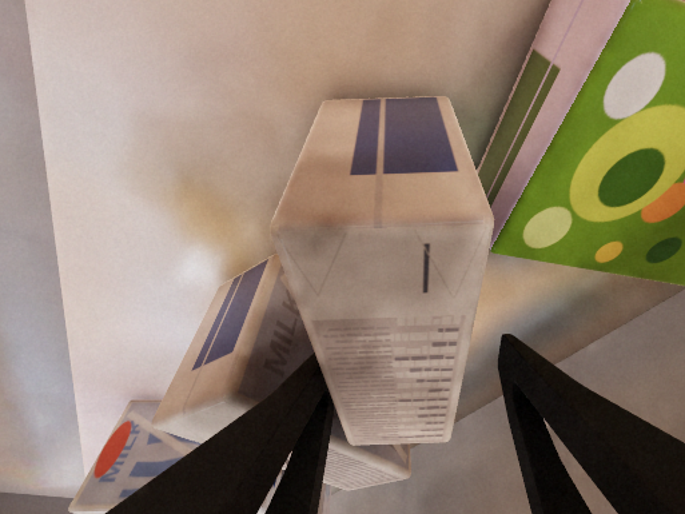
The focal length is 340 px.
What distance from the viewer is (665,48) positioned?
53 mm

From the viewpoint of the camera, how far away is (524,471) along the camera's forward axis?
0.084 m

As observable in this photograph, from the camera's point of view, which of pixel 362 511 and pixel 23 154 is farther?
pixel 23 154

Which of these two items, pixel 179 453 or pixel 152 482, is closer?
pixel 152 482

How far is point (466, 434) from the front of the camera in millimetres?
246

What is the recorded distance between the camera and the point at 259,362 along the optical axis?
11.9cm

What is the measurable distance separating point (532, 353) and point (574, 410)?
2.6 centimetres

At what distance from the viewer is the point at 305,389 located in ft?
0.272

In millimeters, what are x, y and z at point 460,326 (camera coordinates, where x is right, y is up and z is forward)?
(27, -15, 72)

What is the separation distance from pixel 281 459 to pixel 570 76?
99 mm

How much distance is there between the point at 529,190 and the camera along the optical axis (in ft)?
0.251

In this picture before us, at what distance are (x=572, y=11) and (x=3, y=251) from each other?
1767mm

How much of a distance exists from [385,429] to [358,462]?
3.7 centimetres

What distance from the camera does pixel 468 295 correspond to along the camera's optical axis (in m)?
0.065

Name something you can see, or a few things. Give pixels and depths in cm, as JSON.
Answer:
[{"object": "green carton", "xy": [637, 166], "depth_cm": 6.8}, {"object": "white carton", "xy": [389, 186], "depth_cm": 6.3}]

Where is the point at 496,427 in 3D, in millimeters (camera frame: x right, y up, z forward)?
(109, -119, 221)

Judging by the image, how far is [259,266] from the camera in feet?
0.495

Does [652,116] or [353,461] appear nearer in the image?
[652,116]
